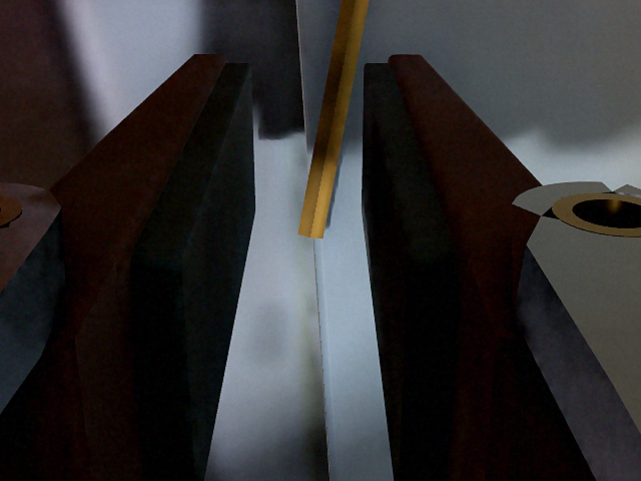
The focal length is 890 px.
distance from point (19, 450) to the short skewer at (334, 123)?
86 mm.

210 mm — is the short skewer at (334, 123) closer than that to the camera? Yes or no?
Yes.

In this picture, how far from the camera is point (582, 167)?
128 mm.

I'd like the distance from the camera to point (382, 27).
124 mm.

